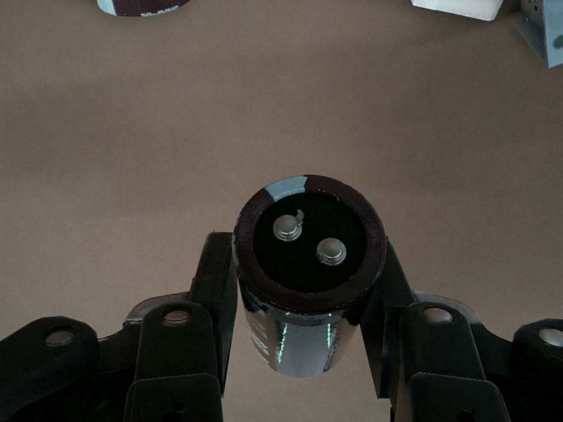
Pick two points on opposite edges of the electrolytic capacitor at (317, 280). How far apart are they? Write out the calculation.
Physical size ~ 2.9 cm
Endpoints: (232, 243), (368, 302)
Apparent size = sqrt((368 - 232)**2 + (302 - 243)**2) = 148 px
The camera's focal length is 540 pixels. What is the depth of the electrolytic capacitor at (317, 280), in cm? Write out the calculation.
Depth = focal length * physical size / apparent size = 540 * 2.9 / 148 = 10.6 cm
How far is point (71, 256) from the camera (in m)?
0.269
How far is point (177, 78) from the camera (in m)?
0.203
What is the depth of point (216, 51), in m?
0.196
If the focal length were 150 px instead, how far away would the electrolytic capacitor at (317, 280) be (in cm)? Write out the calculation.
Depth = focal length * physical size / apparent size = 150 * 2.9 / 148 = 2.9 cm
